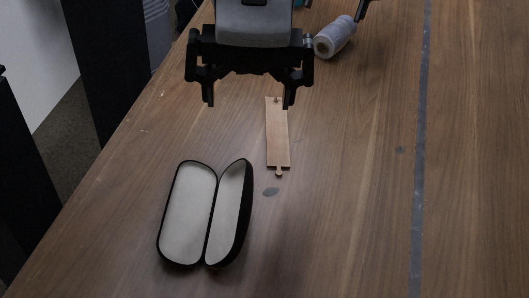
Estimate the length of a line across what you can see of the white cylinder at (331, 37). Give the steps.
Actual size ≈ 10.4 cm
Edges: (315, 54), (352, 18)
Size in the image = √((352 - 315)² + (54 - 18)²) = 52 px
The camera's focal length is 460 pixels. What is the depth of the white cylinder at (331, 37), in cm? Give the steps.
Depth = focal length × actual size / size in the image = 460 × 10.4 / 52 = 92.0 cm
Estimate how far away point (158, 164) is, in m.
0.693
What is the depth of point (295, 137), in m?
0.754
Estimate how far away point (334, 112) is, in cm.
79.9
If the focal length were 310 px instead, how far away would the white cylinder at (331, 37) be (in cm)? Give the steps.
Depth = focal length × actual size / size in the image = 310 × 10.4 / 52 = 62.0 cm
